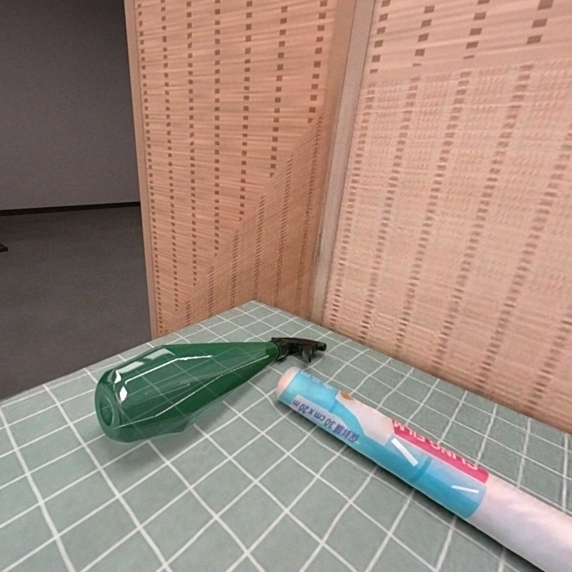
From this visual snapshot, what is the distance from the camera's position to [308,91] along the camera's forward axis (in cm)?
53.9

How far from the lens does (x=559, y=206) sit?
37.4 cm

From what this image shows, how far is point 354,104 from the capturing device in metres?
0.50

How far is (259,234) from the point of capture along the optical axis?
0.67 meters

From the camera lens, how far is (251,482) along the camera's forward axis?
31.2 centimetres

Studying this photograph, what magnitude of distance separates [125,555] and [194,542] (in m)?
0.05

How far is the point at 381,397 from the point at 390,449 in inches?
4.98

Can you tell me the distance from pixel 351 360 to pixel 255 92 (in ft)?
1.66

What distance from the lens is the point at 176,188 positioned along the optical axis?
77.4 centimetres

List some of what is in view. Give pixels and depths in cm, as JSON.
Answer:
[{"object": "green spray bottle", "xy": [140, 399], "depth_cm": 29.5}]

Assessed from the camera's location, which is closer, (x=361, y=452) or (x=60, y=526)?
(x=60, y=526)

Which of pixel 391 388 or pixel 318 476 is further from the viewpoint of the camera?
pixel 391 388

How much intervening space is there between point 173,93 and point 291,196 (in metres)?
0.36

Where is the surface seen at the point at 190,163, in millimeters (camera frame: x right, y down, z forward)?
(-213, -273, 729)

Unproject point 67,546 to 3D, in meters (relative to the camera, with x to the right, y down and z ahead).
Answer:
(-0.169, 0.200, 0.251)

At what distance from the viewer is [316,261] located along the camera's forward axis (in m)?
0.59

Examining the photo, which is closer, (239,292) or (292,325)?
(292,325)

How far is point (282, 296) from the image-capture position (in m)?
0.68
